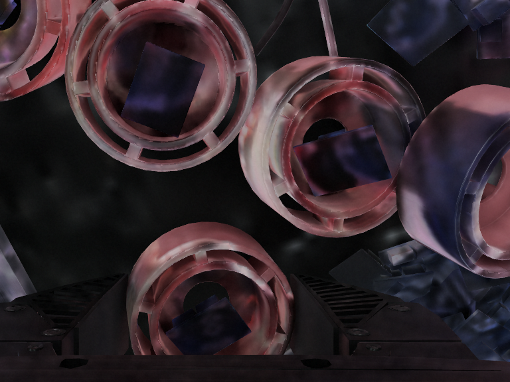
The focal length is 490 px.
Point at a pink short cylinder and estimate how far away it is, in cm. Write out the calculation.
Location: (222, 325)
Edges: (127, 288), (291, 288)
Size in pixels = 291 − 127 = 164 px
Actual size ≈ 5.5 cm
Distance = focal length × actual size ÷ size in pixels = 490 × 5.5 ÷ 164 = 16.4 cm
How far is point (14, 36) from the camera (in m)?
0.153
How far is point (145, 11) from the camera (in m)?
0.140
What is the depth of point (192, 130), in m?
0.154
